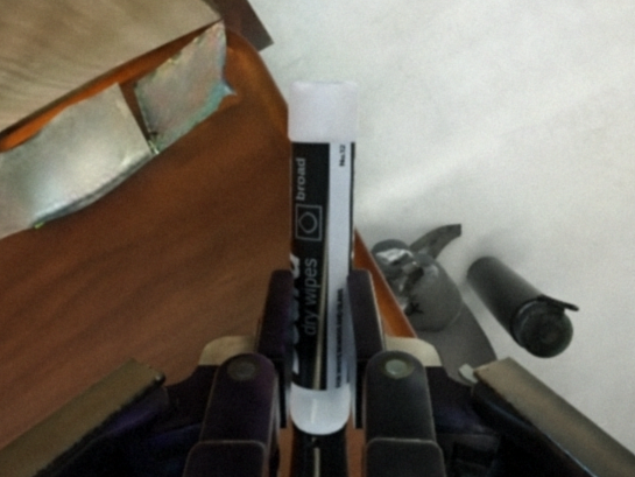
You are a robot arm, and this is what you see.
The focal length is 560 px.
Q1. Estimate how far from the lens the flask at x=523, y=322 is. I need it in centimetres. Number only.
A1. 74.5

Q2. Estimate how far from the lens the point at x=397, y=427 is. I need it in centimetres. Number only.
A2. 9.8

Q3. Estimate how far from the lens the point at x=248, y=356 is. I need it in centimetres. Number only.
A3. 11.6

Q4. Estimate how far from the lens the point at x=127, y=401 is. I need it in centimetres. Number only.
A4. 10.3

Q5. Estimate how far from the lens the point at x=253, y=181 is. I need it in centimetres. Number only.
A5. 18.3

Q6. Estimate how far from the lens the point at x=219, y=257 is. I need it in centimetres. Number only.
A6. 18.9

